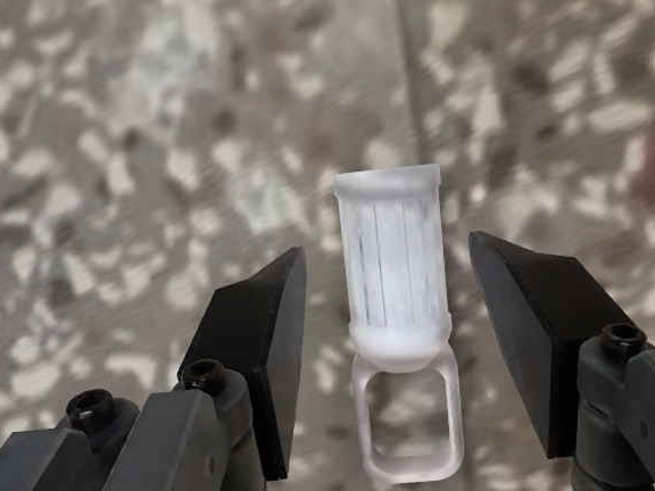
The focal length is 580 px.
Say the depth of the white plastic cap near (390, 289). Answer in millimetres. Just the number.
141
How much distance separates the camera from the point at (216, 479), in millimetres? Just the number.
65
Taking 50 mm as the threshold, is the point at (258, 442) beyond it from the camera?
yes
